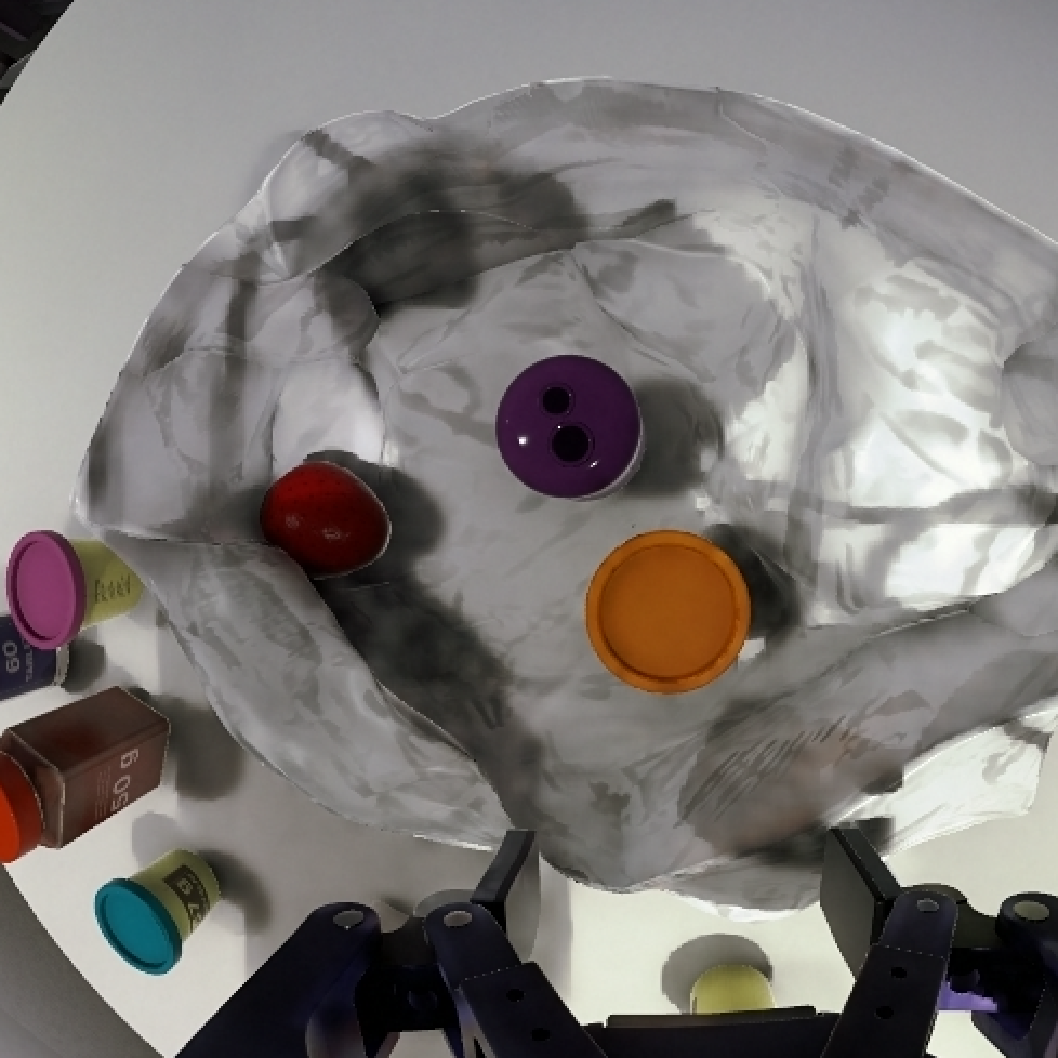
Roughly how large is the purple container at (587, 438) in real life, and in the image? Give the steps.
True size ≈ 4.5 cm
Opposite edges: (496, 428), (644, 428)
Size in the image = 644 - 496 = 148 px
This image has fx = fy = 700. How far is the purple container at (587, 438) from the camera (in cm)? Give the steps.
Distance = focal length · true size / size in the image = 700 · 4.5 / 148 = 21.3 cm
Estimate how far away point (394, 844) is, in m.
0.29
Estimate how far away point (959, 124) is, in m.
0.24
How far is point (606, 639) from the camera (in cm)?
21.7
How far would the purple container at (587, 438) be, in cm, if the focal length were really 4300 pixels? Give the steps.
Distance = focal length · true size / size in the image = 4300 · 4.5 / 148 = 130.7 cm
